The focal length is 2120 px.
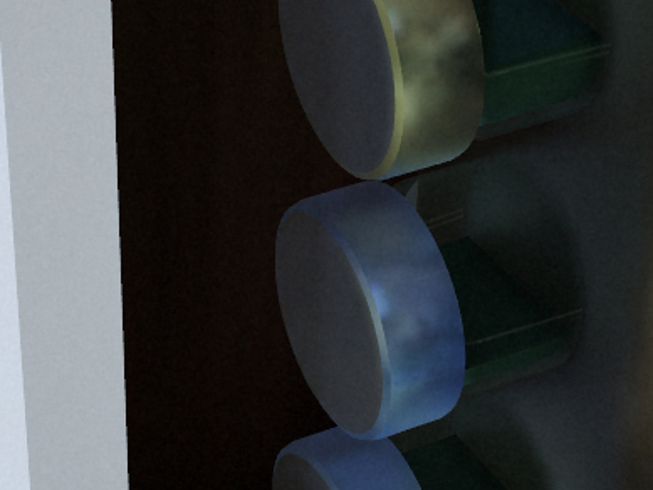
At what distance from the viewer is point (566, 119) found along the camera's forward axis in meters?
0.379

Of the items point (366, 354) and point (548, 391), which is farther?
point (548, 391)

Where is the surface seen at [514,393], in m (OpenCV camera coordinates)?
(0.037, 0.030, 0.422)

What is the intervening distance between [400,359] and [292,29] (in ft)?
0.201

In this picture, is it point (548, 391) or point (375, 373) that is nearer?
point (375, 373)

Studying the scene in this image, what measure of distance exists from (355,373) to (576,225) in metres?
0.048

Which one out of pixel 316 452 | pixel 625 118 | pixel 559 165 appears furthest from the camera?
pixel 316 452

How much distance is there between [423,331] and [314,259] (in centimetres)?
2.7

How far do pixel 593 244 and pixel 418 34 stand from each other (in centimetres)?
6.2

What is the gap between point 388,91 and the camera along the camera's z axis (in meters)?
0.346

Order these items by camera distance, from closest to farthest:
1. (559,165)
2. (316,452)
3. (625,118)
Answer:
(625,118) → (559,165) → (316,452)

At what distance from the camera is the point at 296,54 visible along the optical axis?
14.78 inches

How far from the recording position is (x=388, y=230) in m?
0.376

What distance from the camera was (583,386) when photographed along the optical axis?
39.6cm

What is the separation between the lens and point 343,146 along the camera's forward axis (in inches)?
14.49

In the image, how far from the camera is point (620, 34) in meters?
0.357

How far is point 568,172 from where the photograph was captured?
383 millimetres

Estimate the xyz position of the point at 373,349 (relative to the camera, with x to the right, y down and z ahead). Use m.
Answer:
(0.008, 0.019, 0.374)

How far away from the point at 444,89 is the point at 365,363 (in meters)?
0.059

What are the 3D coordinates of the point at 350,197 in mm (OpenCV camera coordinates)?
(4, -9, 384)

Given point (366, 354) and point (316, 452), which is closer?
point (366, 354)

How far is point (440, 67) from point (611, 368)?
0.243ft

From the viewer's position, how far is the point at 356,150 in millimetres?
363
